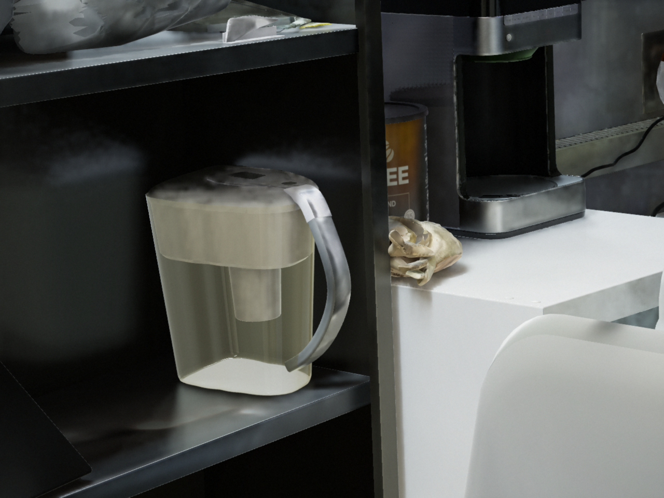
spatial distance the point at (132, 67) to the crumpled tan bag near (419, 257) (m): 0.47
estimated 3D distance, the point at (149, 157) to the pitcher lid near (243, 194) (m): 0.23
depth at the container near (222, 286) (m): 2.71
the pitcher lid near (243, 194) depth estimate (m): 2.68
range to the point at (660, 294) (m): 2.69
